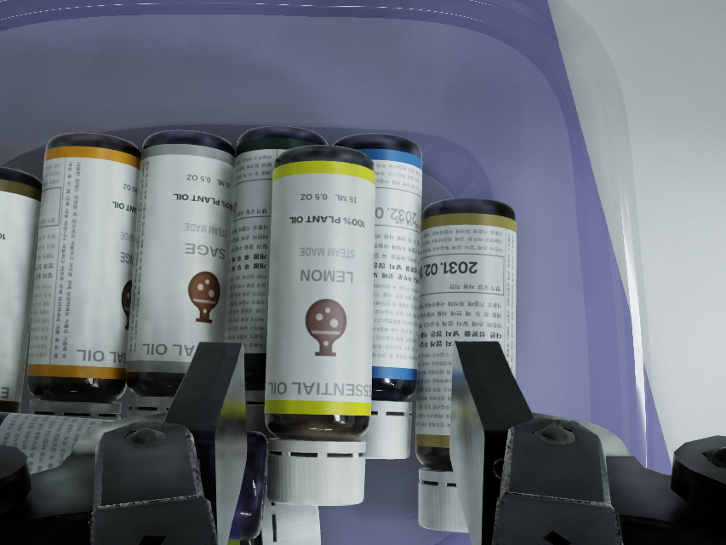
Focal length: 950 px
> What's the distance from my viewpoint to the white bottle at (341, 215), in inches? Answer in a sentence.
From the lens, the white bottle at (341, 215) is about 8.2 in away.
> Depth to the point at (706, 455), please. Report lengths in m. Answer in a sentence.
From the lens, the point at (706, 455) is about 0.111 m away.
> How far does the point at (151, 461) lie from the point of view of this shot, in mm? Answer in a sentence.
The point at (151, 461) appears at a camera distance of 110 mm.
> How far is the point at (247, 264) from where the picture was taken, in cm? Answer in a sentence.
From where the picture was taken, the point at (247, 264) is about 22.9 cm away.
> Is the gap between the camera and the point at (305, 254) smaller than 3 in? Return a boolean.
false
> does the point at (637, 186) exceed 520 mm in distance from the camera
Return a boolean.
false
